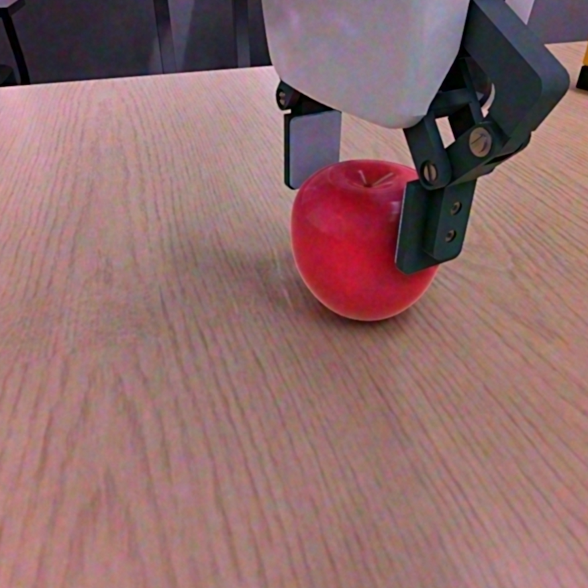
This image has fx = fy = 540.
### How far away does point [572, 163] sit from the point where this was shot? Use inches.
17.4

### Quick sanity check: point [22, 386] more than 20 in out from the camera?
Nope

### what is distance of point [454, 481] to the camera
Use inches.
7.8

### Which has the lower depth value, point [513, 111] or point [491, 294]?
point [513, 111]

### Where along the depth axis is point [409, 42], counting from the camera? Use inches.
6.6

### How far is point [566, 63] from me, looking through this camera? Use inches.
28.2

